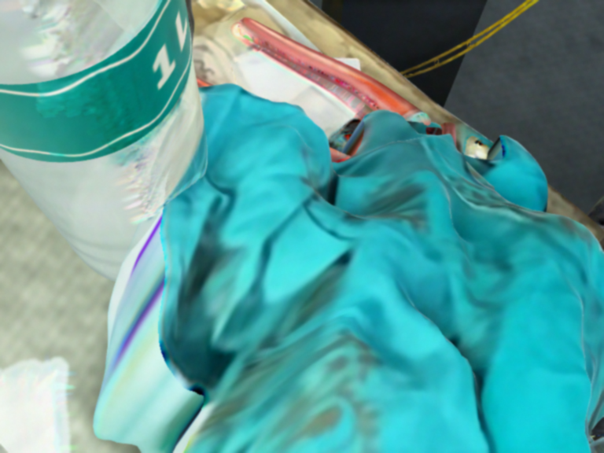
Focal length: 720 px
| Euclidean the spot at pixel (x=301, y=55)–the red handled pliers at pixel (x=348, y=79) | 3 cm |
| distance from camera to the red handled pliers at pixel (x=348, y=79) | 38 cm |
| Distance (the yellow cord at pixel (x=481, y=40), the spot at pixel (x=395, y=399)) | 52 cm |
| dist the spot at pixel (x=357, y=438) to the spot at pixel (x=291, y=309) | 7 cm |
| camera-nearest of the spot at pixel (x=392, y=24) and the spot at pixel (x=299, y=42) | the spot at pixel (x=299, y=42) |
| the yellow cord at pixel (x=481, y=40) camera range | 66 cm |
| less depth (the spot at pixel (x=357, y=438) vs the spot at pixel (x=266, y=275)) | the spot at pixel (x=357, y=438) |
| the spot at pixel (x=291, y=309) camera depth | 27 cm |
